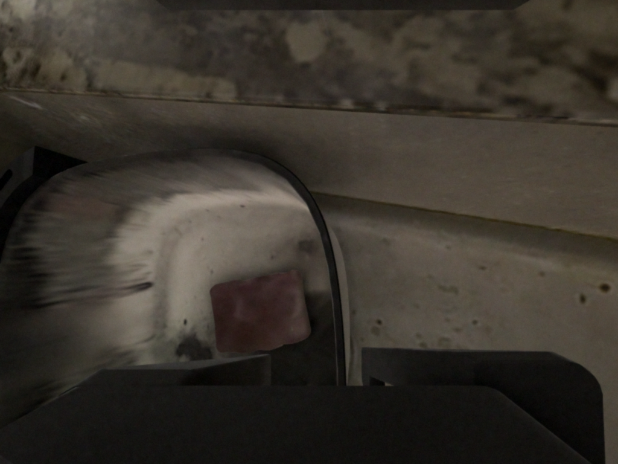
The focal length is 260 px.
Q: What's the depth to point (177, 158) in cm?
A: about 14.8 centimeters
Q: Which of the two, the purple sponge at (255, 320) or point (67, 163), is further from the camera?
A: the purple sponge at (255, 320)
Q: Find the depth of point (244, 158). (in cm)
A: about 13.5 centimeters
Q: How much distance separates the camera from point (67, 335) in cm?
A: about 20.4 centimeters
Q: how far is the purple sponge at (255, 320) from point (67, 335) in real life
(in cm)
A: about 14.5 centimeters
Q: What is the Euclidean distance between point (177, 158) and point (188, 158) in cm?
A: about 0.7 centimeters
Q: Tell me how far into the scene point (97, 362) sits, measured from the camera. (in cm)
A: about 22.2 centimeters
